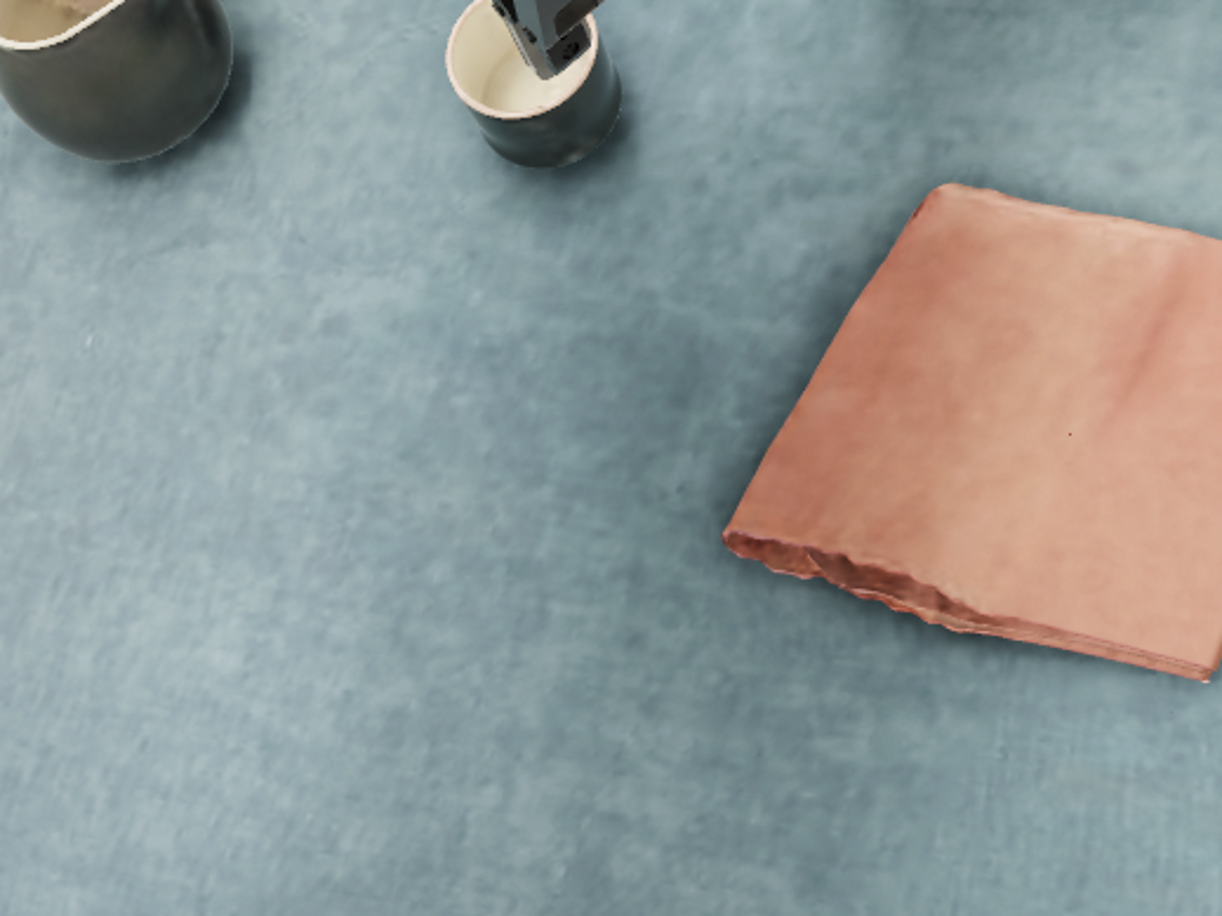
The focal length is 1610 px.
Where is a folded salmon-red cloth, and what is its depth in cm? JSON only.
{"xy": [1173, 403], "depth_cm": 54.3}
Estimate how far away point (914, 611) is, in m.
0.54
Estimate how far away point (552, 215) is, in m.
0.61
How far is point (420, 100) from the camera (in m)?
0.63
